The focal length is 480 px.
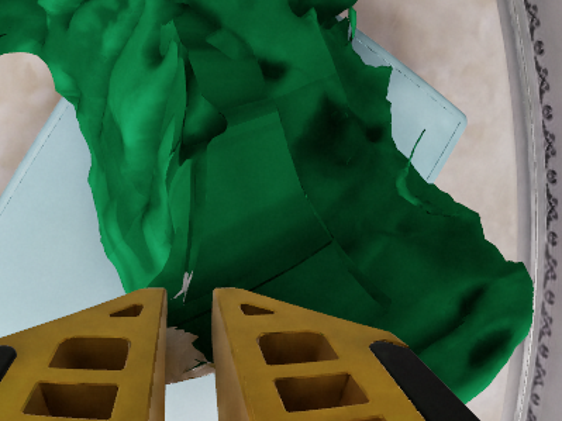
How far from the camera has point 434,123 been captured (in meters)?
0.254

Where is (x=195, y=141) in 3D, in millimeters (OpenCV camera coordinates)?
(-24, -19, 131)

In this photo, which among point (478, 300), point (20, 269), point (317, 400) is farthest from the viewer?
point (20, 269)

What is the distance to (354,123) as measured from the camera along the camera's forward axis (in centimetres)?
16.7

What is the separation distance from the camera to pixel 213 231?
108 mm

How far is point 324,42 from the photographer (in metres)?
0.166

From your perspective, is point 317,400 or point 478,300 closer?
point 317,400

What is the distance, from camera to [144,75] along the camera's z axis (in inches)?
5.33

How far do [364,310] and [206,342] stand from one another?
0.141 ft

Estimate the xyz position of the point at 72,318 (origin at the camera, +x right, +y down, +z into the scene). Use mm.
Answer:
(-32, 18, 70)

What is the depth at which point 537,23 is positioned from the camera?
38.6 cm

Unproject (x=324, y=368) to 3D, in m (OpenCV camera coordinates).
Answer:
(0.006, 0.021, 0.062)

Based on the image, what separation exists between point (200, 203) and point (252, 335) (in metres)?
0.050

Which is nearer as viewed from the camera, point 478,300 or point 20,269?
point 478,300

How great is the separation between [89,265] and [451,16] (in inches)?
12.14

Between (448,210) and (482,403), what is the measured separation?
0.328 metres

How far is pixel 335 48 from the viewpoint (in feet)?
0.571

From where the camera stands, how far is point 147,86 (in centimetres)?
13.4

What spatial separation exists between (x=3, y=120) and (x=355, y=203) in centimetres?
26.4

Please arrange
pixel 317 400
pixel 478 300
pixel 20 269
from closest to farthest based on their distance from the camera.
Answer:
pixel 317 400, pixel 478 300, pixel 20 269

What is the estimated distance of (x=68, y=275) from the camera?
233mm

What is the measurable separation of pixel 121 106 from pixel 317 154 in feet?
0.215
